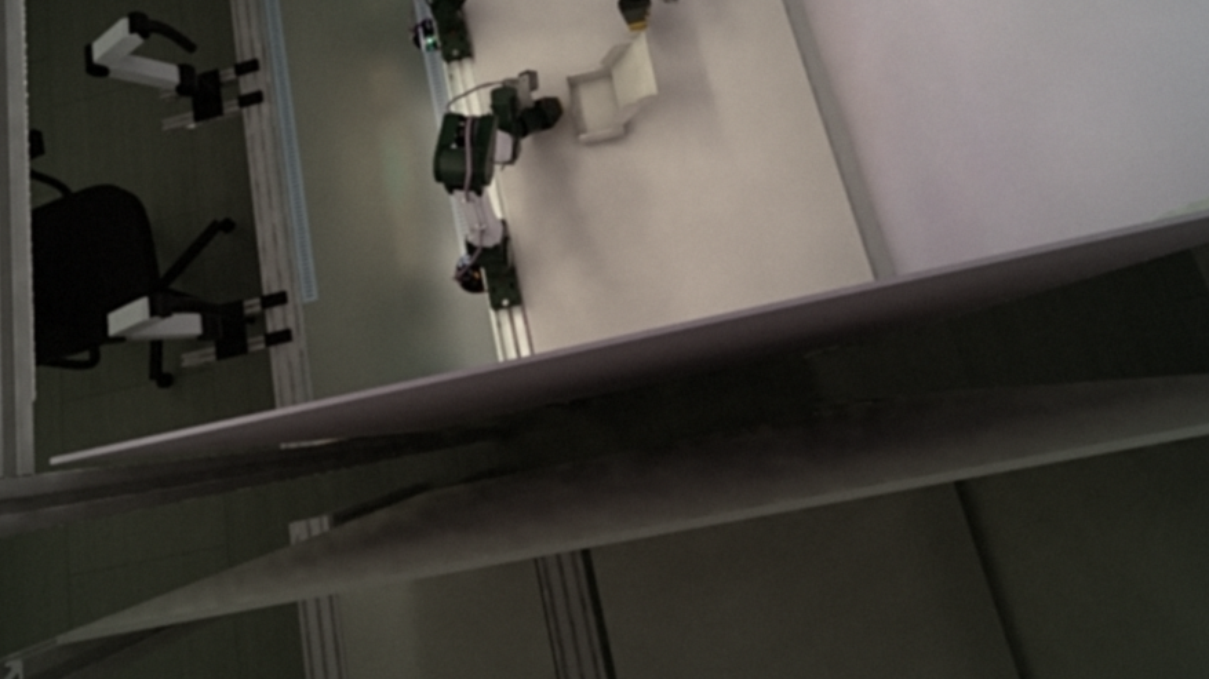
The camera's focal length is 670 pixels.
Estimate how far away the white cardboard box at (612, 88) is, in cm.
143.1
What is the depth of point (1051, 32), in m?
0.791
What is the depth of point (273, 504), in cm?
223.6
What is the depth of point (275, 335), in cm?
152.5
